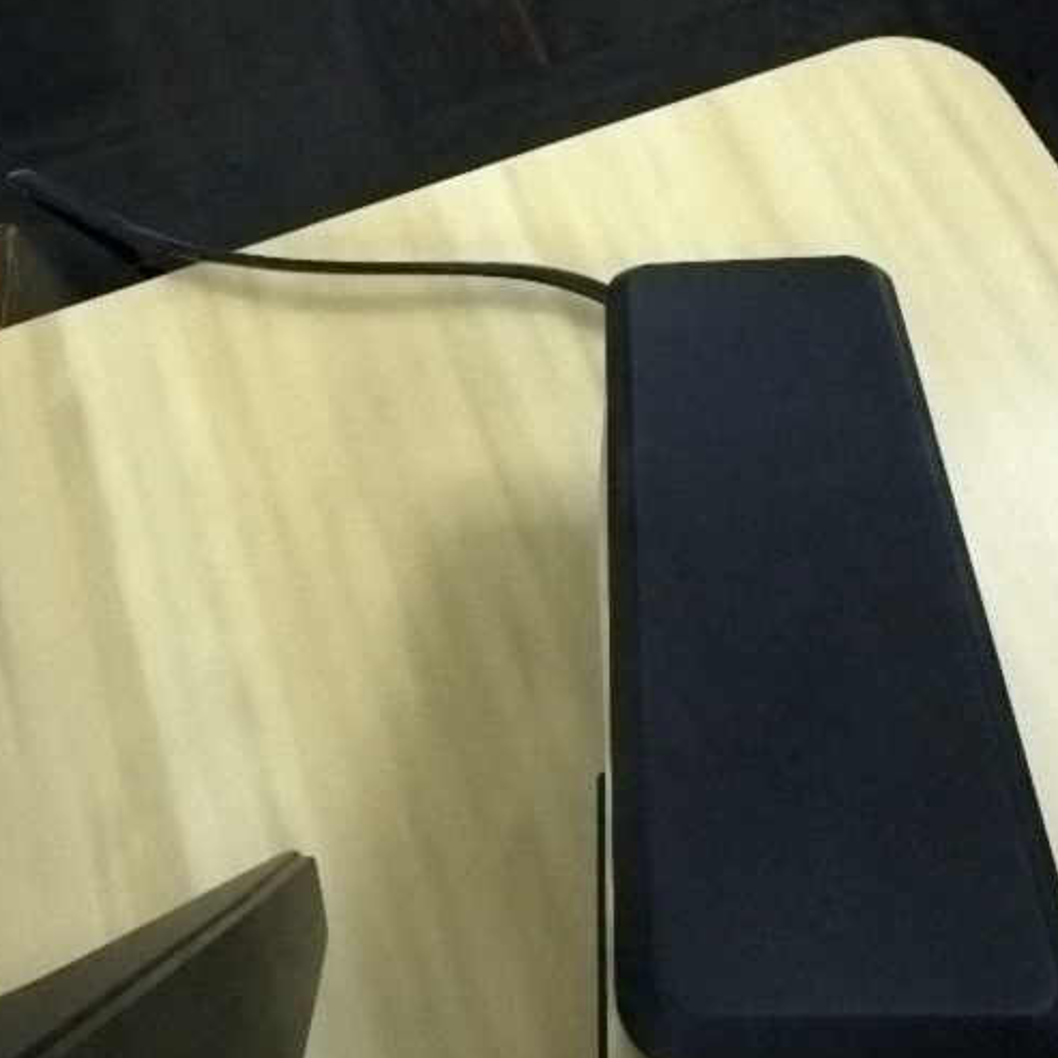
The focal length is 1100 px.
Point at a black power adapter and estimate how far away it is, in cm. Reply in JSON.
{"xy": [895, 1052], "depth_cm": 6.7}
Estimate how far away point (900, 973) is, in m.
0.068
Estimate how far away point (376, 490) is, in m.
0.164
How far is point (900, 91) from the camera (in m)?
0.191
